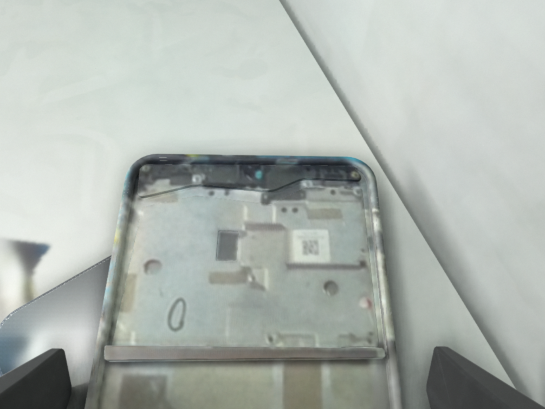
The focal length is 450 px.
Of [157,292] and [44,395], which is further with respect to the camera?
[157,292]

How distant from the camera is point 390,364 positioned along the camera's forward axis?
113mm

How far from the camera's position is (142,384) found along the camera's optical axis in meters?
0.112

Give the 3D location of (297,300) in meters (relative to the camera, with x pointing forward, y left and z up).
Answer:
(0.122, -0.007, -0.026)

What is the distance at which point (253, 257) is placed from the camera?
0.127 m

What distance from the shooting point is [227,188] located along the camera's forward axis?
13.7 centimetres

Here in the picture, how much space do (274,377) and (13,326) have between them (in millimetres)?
71

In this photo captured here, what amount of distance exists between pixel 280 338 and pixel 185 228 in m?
0.041

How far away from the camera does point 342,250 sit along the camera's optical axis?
0.422 ft

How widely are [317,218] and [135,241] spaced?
0.053 meters

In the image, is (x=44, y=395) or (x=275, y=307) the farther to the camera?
(x=275, y=307)

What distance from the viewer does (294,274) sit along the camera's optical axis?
0.125 meters

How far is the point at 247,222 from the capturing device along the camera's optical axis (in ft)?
0.433

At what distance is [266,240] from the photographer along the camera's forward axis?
130 mm

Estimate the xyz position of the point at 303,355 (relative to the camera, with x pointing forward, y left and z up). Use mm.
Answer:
(112, -8, -38)

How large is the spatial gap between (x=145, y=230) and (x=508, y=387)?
3.81 inches

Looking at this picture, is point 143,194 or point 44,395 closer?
point 44,395

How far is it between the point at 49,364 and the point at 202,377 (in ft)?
0.116

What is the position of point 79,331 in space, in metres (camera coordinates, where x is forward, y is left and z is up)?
(0.120, 0.051, -0.034)

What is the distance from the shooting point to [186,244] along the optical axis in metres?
0.128
